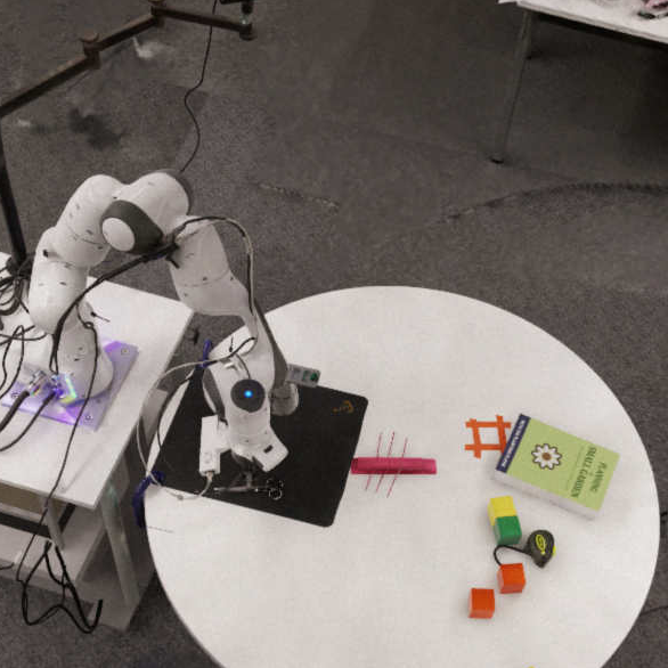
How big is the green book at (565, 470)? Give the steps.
Physical span ≈ 25.2 cm
Endpoints: (506, 446), (607, 488)
Span in pixels = sqrt((607 - 506)^2 + (488 - 446)^2) = 109 px
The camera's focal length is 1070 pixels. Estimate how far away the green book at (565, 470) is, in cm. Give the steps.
Depth = focal length * physical span / span in pixels = 1070 * 25.2 / 109 = 247.4 cm
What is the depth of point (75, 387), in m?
2.429
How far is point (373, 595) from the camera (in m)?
2.320
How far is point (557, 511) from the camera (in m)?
2.488
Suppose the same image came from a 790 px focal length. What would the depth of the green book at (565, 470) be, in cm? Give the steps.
Depth = focal length * physical span / span in pixels = 790 * 25.2 / 109 = 182.6 cm
